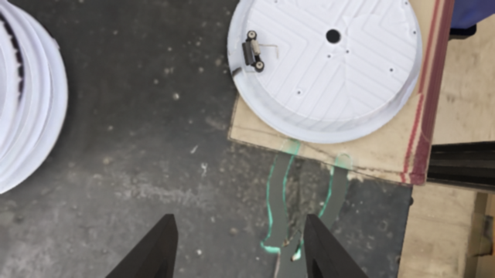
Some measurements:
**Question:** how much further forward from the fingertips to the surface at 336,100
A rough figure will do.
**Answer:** 5 inches

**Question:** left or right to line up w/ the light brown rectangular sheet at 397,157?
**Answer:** right

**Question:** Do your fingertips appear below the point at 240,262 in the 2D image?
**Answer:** no

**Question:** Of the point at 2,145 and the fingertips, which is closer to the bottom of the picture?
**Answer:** the fingertips

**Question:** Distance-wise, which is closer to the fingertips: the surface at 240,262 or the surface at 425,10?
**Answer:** the surface at 240,262

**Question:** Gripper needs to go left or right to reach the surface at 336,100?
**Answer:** right

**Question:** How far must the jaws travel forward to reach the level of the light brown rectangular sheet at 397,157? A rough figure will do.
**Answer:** 5 inches

